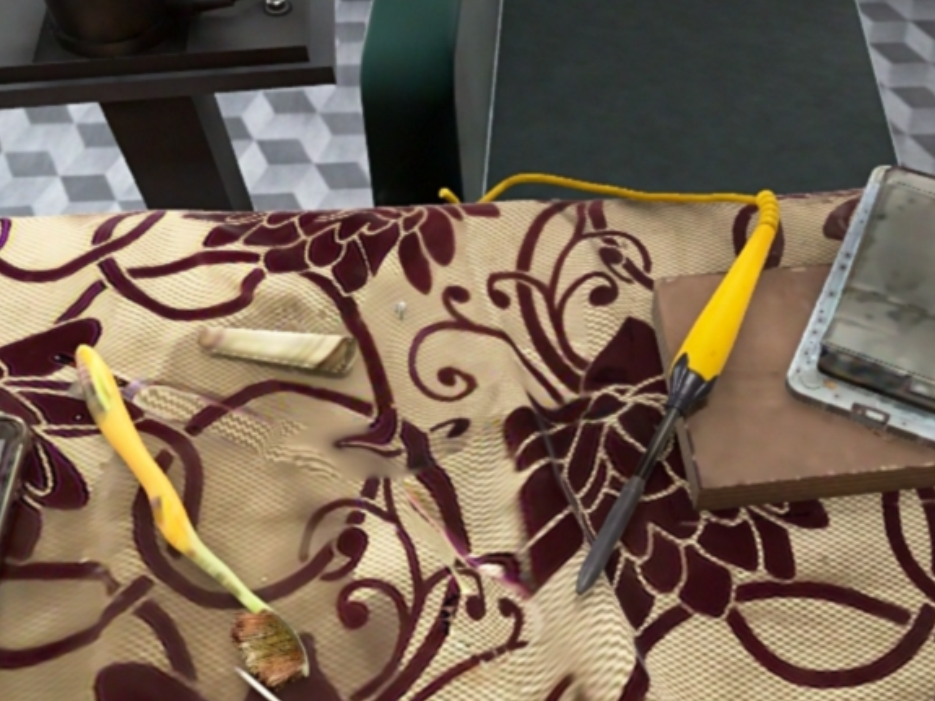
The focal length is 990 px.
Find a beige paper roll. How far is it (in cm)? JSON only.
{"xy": [332, 358], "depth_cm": 44.5}
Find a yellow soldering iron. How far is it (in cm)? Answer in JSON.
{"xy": [722, 326], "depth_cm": 42.7}
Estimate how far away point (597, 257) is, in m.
0.49
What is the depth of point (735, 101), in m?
0.92
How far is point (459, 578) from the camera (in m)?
0.40
